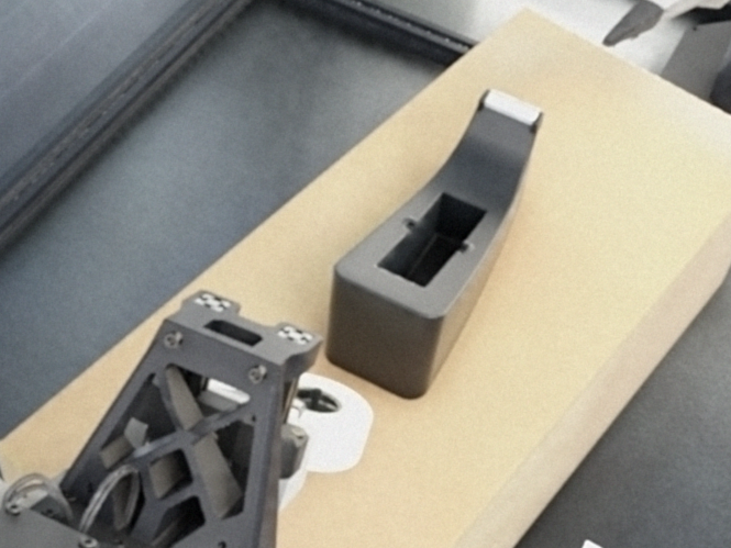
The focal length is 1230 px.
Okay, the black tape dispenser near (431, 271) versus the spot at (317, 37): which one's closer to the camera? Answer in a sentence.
Looking at the black tape dispenser near (431, 271) and the spot at (317, 37), the camera sits closer to the black tape dispenser near (431, 271).

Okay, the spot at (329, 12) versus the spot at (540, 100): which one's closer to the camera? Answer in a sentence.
Looking at the spot at (329, 12) and the spot at (540, 100), the camera sits closer to the spot at (540, 100).

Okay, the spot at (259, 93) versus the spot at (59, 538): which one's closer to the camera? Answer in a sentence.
Looking at the spot at (259, 93) and the spot at (59, 538), the camera sits closer to the spot at (59, 538).

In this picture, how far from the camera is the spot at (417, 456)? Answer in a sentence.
Seen from the camera, the spot at (417, 456) lies at a depth of 55.6cm.

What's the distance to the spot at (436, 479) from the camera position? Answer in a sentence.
Looking through the camera, the spot at (436, 479) is about 54.9cm away.

